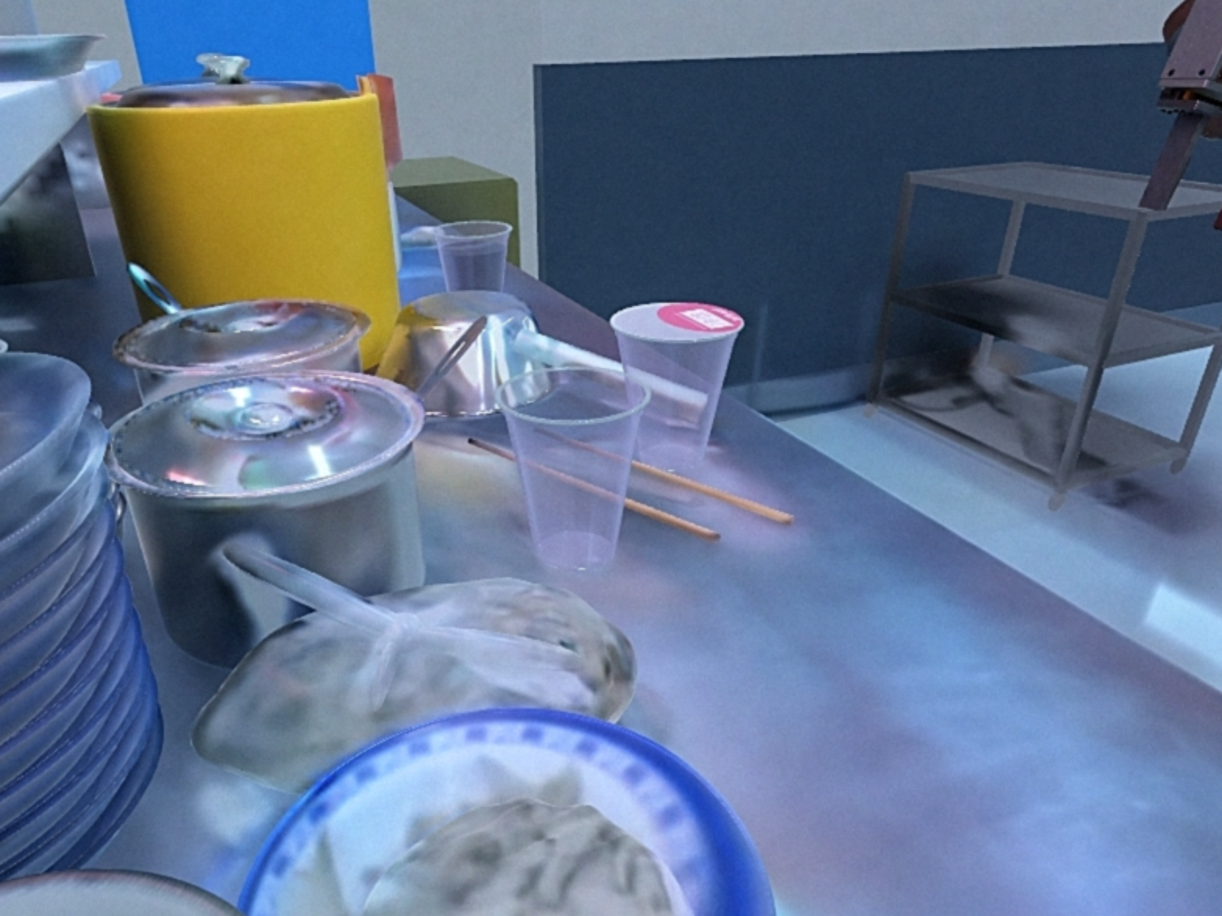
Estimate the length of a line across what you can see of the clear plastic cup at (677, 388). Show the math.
True size ≈ 13.3 cm
Endpoints: (677, 302), (677, 470)
Apparent size = 470 − 302 = 168 px
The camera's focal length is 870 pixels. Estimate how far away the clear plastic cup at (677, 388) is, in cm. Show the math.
Depth = focal length × true size / apparent size = 870 × 13.3 / 168 = 68.9 cm
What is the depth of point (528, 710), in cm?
36.7
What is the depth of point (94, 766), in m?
0.304
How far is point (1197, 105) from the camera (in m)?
0.671
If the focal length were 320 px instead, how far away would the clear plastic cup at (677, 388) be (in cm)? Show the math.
Depth = focal length × true size / apparent size = 320 × 13.3 / 168 = 25.3 cm
